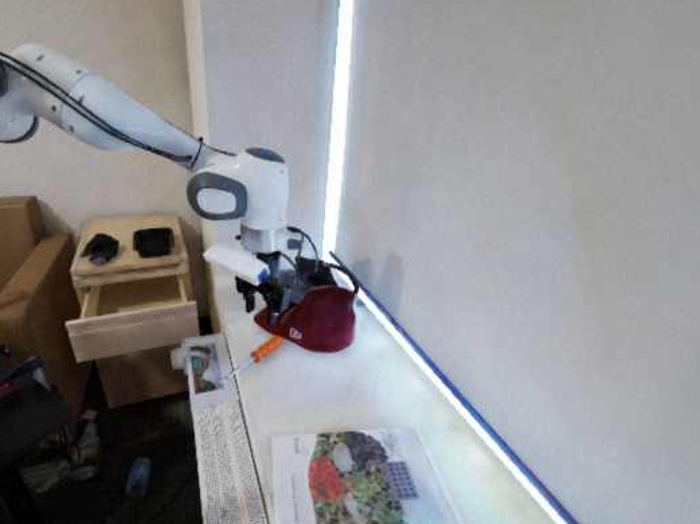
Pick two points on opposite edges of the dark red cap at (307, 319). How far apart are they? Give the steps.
Real size ≈ 26.2 cm
Edge pixels: (254, 319), (356, 319)
Apparent size = 356 - 254 = 102 px
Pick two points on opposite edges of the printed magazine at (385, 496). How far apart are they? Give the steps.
Real size ≈ 27.8 cm
Edge pixels: (274, 509), (448, 490)
Apparent size = sqrt((448 - 274)^2 + (509 - 490)^2) = 175 px
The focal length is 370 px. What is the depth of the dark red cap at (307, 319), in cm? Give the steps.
Distance from the camera = focal length * real size / apparent size = 370 * 26.2 / 102 = 95.0 cm
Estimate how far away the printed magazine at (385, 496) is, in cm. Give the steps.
Distance from the camera = focal length * real size / apparent size = 370 * 27.8 / 175 = 58.8 cm
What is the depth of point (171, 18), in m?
1.500
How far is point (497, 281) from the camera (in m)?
0.607
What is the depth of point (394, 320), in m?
0.934
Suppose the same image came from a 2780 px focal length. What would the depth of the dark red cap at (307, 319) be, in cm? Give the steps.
Distance from the camera = focal length * real size / apparent size = 2780 * 26.2 / 102 = 714.1 cm
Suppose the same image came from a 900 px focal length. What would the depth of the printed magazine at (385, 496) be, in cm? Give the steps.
Distance from the camera = focal length * real size / apparent size = 900 * 27.8 / 175 = 143.0 cm
